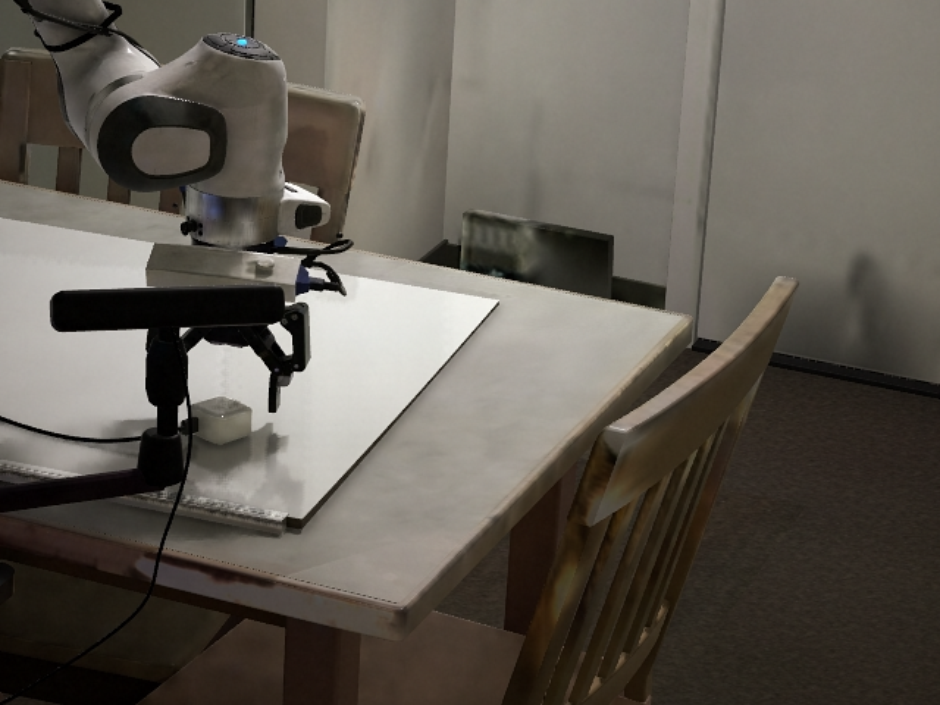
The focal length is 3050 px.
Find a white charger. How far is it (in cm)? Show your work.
Location: (221, 429)
Edge pixels: (198, 420), (252, 420)
Size in the image = 252 − 198 = 54 px
Real size ≈ 4.9 cm
Depth = focal length × real size / size in the image = 3050 × 4.9 / 54 = 276.8 cm
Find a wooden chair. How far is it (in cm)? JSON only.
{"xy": [624, 448], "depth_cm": 252.1}
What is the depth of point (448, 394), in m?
2.915
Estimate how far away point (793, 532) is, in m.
4.456
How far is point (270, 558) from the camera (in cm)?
256.4
